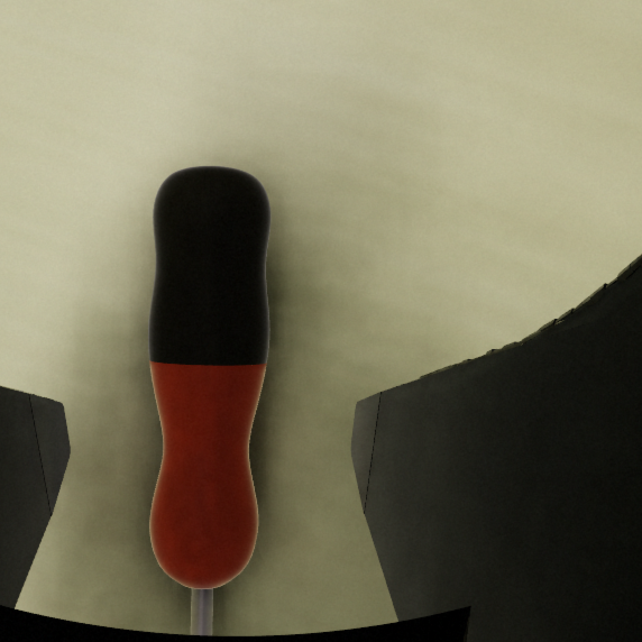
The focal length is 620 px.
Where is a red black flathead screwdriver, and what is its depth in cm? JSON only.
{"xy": [228, 311], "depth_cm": 14.0}
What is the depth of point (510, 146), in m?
0.176
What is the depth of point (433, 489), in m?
0.071
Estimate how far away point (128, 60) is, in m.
0.179
